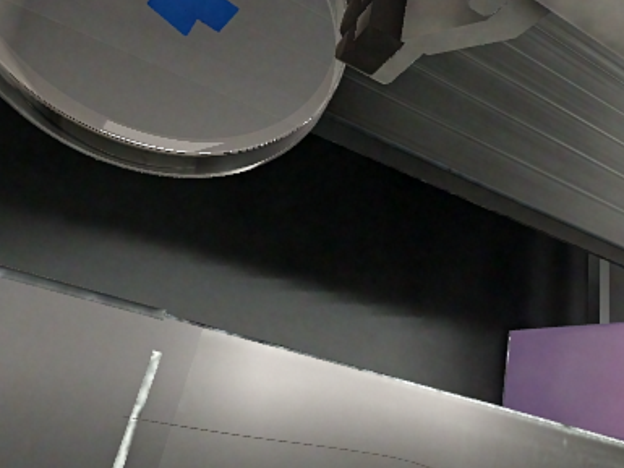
**Question:** The point at x=277, y=237 is how far from the camera? In mm, please. Number only.
**Answer:** 296

**Question:** i need the depth for the point at x=438, y=386
In mm, please. Number only.
**Answer:** 318

**Question:** I'd like the distance from the camera to the point at x=18, y=358. In mm, please. Number only.
**Answer:** 101

